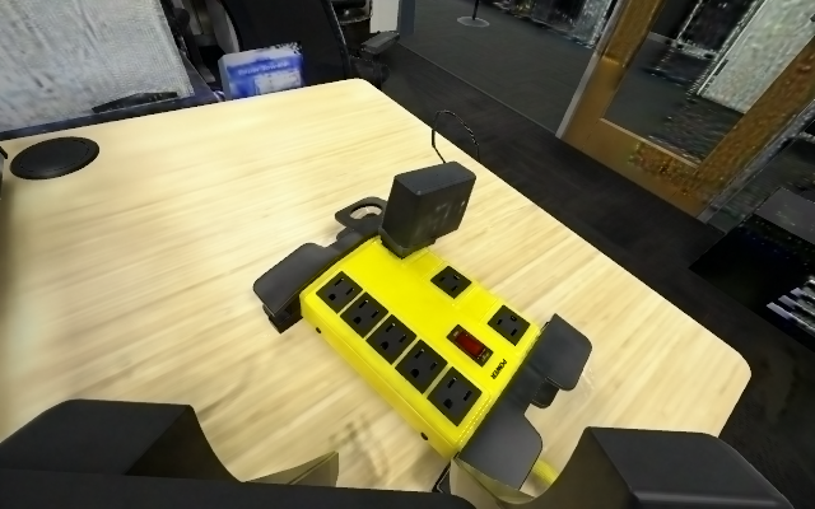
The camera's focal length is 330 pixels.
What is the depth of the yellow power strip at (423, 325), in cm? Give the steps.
Actual size ≈ 21.6 cm
Edge pixels: (337, 234), (541, 450)
Size in pixels = √((541 − 337)² + (450 − 234)²) = 297 px
Depth = focal length × actual size / size in pixels = 330 × 21.6 / 297 = 24.0 cm
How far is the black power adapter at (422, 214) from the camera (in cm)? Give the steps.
Actual size ≈ 7.9 cm
Edge pixels: (409, 254), (439, 164)
Size in pixels = √((439 − 409)² + (254 − 164)²) = 95 px
Depth = focal length × actual size / size in pixels = 330 × 7.9 / 95 = 27.4 cm
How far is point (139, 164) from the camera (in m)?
0.399
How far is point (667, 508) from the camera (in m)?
0.038
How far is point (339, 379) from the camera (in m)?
0.257
